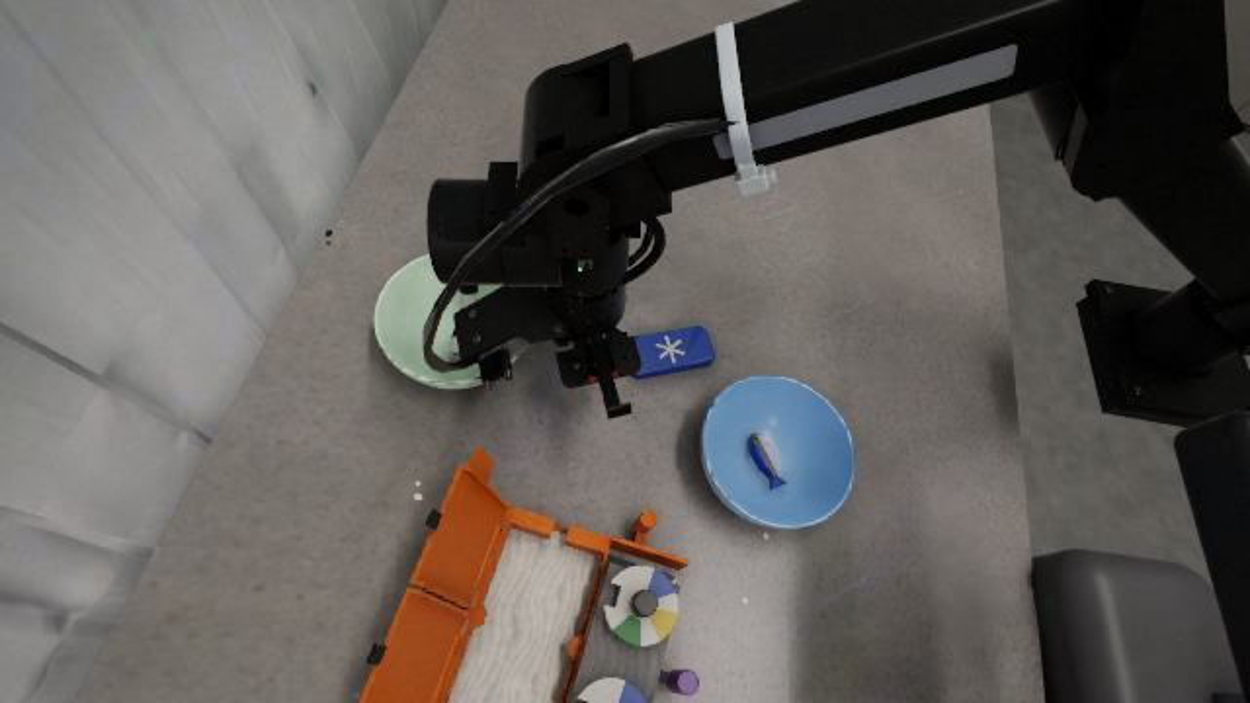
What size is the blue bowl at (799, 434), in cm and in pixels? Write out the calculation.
Physical size ≈ 13.2 cm
Opposite edges: (778, 374), (778, 529)
Size in the image = 529 − 374 = 155 px
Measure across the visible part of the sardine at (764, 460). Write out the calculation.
Physical size ≈ 5.0 cm
Opposite edges: (752, 433), (776, 488)
Size in the image = √((776 − 752)² + (488 − 433)²) = 60 px
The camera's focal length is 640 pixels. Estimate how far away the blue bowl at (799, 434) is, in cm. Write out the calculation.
Distance = focal length × physical size / size in the image = 640 × 13.2 / 155 = 54.5 cm
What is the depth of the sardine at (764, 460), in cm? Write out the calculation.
Distance = focal length × physical size / size in the image = 640 × 5.0 / 60 = 53.3 cm
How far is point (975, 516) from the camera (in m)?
0.57
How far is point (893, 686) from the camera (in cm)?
49.8
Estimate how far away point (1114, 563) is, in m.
0.52
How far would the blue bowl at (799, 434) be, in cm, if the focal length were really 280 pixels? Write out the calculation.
Distance = focal length × physical size / size in the image = 280 × 13.2 / 155 = 23.8 cm
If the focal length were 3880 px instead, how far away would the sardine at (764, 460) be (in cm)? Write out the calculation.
Distance = focal length × physical size / size in the image = 3880 × 5.0 / 60 = 323.3 cm
